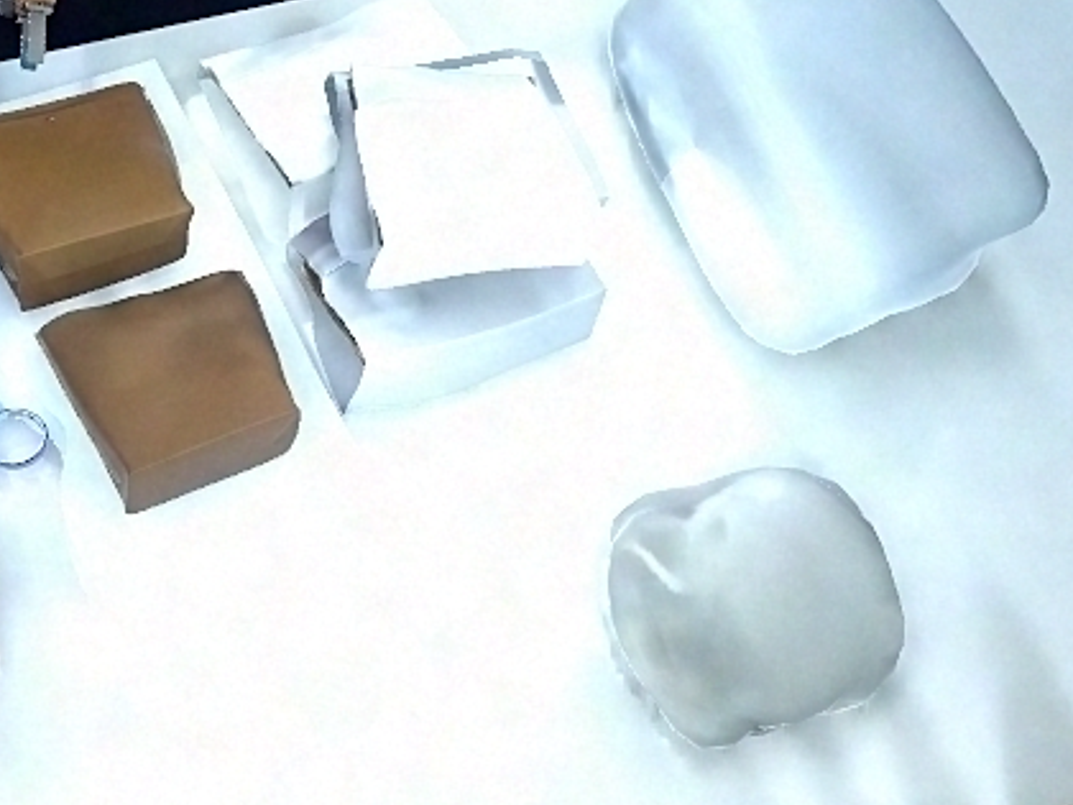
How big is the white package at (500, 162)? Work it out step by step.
Actual size ≈ 31.5 cm
Edges: (362, 175), (577, 156)
Size in pixels = √((577 − 362)² + (175 − 156)²) = 216 px
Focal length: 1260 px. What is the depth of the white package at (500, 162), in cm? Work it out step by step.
Depth = focal length × actual size / size in pixels = 1260 × 31.5 / 216 = 183.8 cm
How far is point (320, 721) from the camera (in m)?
1.785
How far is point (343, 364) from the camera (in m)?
1.978
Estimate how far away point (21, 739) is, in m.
1.688
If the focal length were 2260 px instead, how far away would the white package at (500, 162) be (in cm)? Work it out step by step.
Depth = focal length × actual size / size in pixels = 2260 × 31.5 / 216 = 329.6 cm
